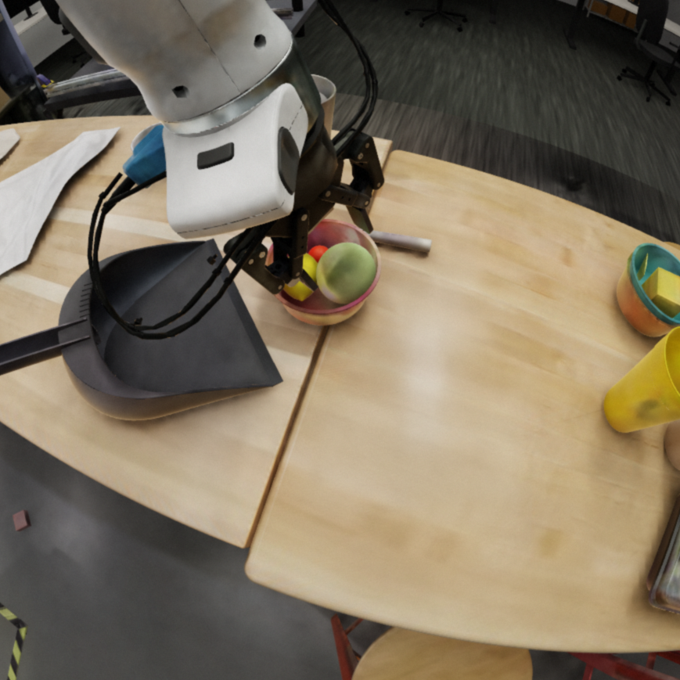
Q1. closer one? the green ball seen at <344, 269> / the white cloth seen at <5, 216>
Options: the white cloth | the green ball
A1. the green ball

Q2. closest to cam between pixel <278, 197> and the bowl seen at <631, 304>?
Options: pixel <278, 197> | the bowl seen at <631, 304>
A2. pixel <278, 197>

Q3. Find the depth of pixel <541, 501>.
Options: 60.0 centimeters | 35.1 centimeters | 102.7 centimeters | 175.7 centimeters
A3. 35.1 centimeters

